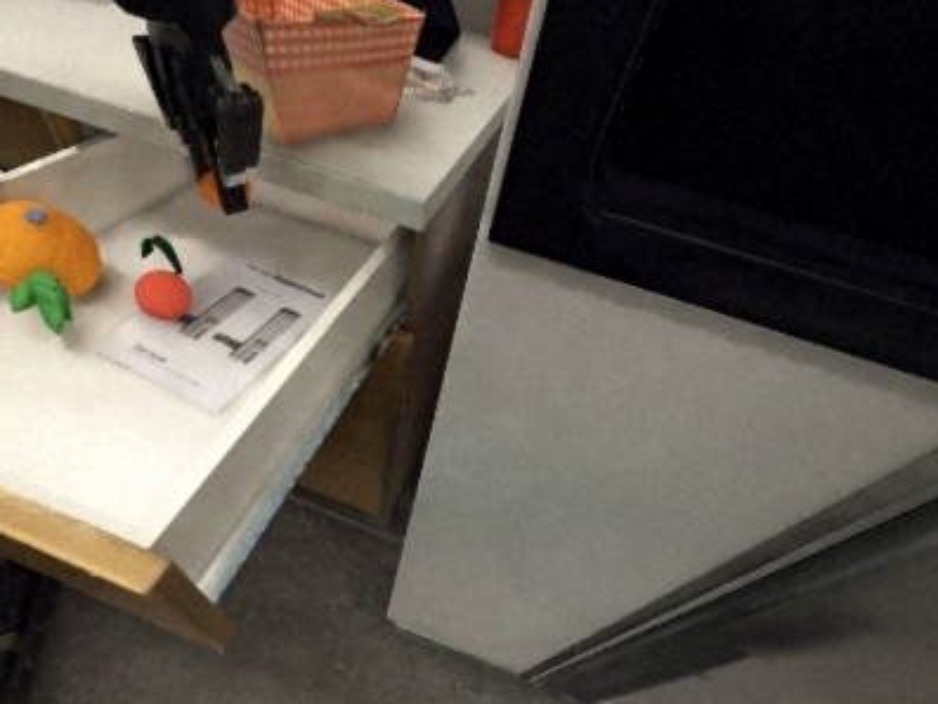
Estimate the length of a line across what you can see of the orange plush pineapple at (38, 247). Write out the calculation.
True size ~ 9.2 cm
Opposite edges: (11, 291), (61, 212)
Size in the image = sqrt((61 - 11)**2 + (291 - 212)**2) = 93 px
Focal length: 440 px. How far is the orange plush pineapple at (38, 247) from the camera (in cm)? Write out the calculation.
Depth = focal length * true size / size in the image = 440 * 9.2 / 93 = 43.5 cm
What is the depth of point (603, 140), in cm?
19.7
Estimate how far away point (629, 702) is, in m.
0.733
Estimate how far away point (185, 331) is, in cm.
47.1
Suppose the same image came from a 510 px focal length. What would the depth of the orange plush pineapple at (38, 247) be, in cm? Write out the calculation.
Depth = focal length * true size / size in the image = 510 * 9.2 / 93 = 50.5 cm
